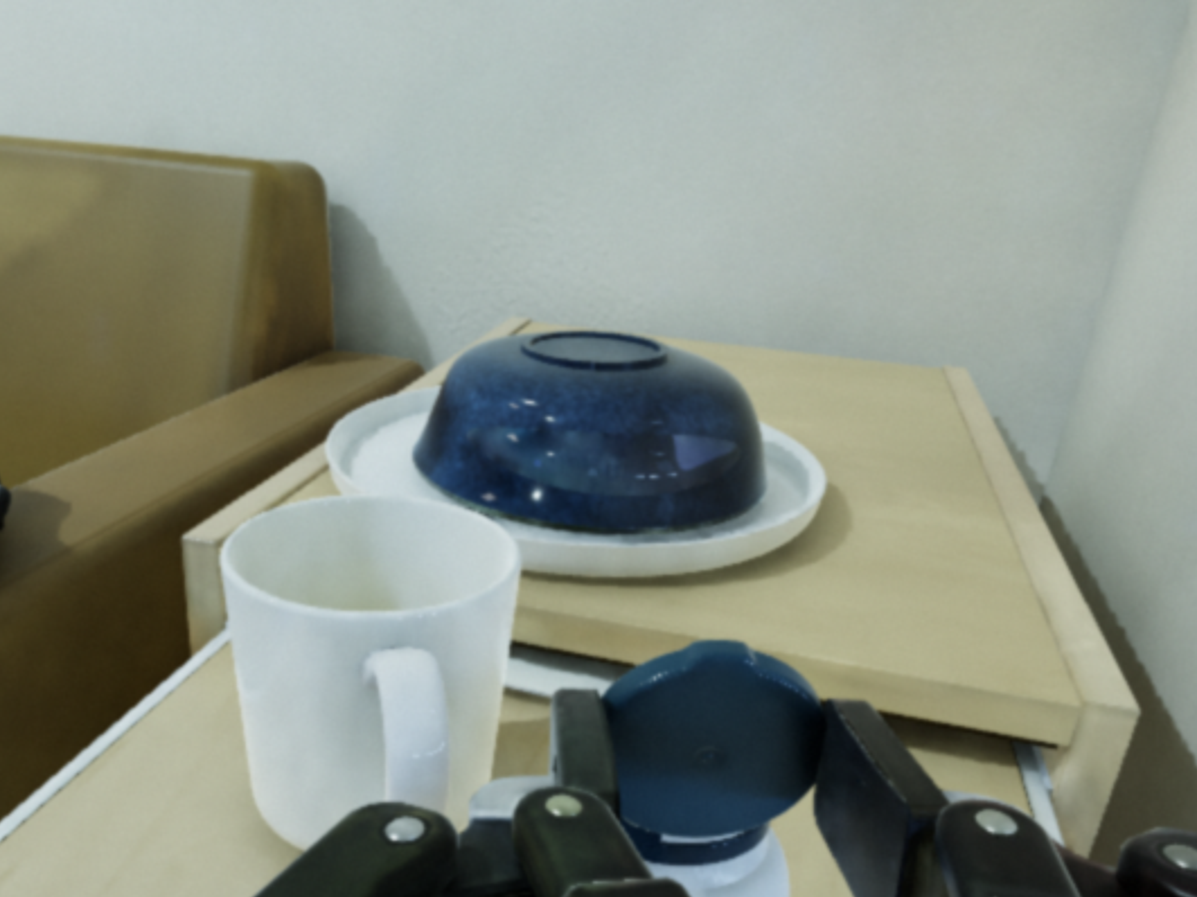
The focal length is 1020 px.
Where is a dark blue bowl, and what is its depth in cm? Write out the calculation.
Location: (596, 420)
Edges: (422, 433), (761, 433)
Span in pixels = 761 - 422 = 339 px
Actual span ≈ 17.0 cm
Distance = focal length * actual span / span in pixels = 1020 * 17.0 / 339 = 51.2 cm
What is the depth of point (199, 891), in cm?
31.5
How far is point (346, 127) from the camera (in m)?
0.950
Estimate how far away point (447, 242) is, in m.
0.964
